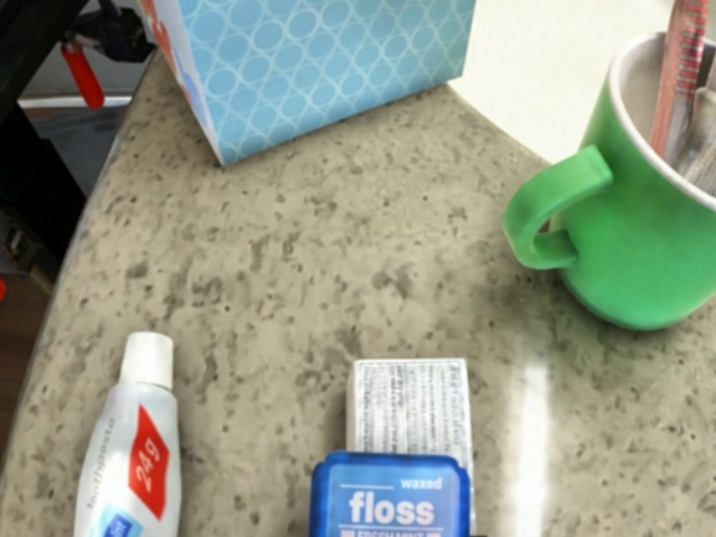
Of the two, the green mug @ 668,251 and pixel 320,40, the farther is pixel 320,40.
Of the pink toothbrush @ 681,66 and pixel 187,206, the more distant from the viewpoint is pixel 187,206.
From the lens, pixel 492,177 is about 0.249 meters away.
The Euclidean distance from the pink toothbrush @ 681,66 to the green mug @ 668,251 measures 0.060 meters.
